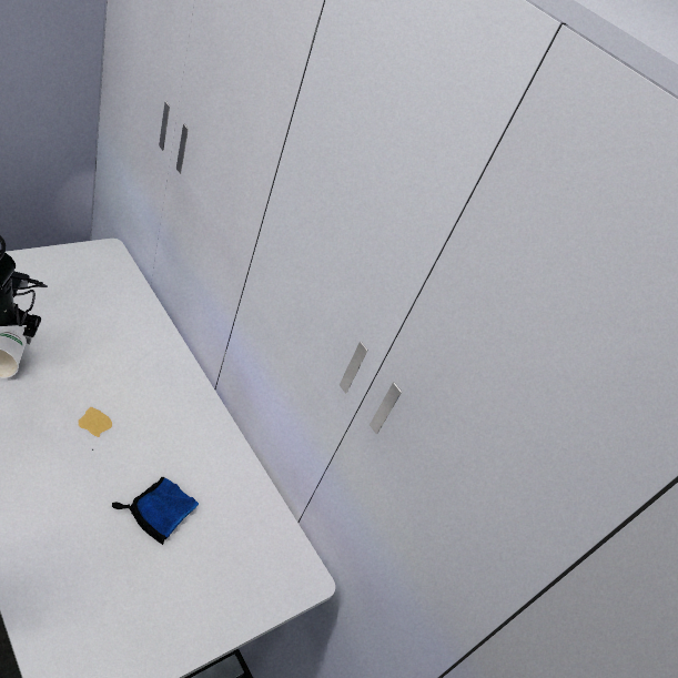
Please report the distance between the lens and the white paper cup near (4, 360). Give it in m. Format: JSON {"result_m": 1.50}
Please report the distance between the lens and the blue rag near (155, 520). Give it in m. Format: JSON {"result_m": 1.32}
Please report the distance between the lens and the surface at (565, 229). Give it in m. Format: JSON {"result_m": 0.81}
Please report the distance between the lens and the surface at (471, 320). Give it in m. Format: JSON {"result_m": 0.96}
